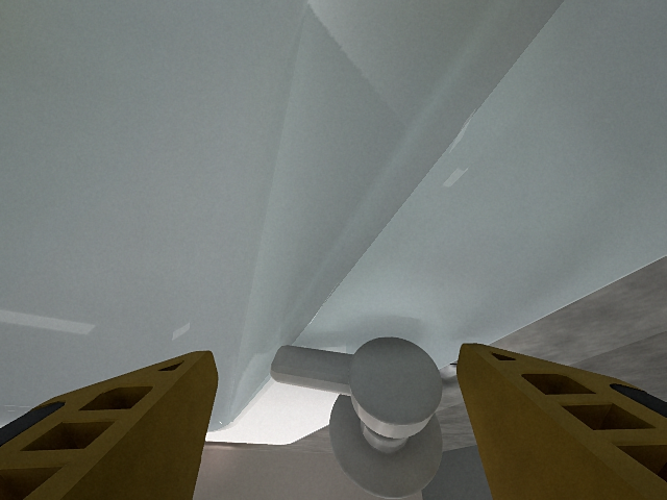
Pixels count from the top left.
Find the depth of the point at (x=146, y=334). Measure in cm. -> about 21.9 cm
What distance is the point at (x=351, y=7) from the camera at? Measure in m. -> about 0.113 m
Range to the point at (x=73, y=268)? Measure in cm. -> about 20.9 cm
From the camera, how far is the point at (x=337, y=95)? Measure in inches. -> about 4.2 in
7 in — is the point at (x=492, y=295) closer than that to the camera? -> yes
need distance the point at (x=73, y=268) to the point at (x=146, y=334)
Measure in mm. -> about 71 mm
